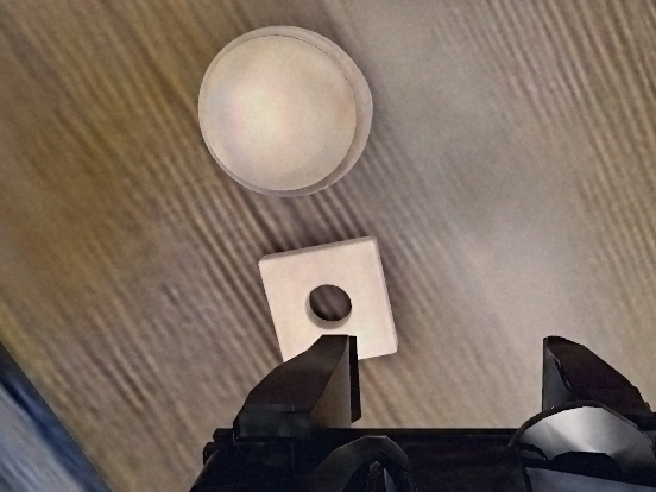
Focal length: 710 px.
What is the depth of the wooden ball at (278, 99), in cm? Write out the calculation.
True span ≈ 4.0 cm
Edge pixels: (278, 35), (278, 189)
Apparent span = 189 - 35 = 154 px
Depth = focal length × true span / apparent span = 710 × 4.0 / 154 = 18.4 cm
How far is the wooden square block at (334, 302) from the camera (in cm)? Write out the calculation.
True span ≈ 4.3 cm
Edge pixels: (271, 314), (387, 293)
Apparent span = √((387 - 271)² + (314 - 293)²) = 118 px
Depth = focal length × true span / apparent span = 710 × 4.3 / 118 = 25.9 cm
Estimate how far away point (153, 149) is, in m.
0.254
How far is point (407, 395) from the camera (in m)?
0.281
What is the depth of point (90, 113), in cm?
25.1
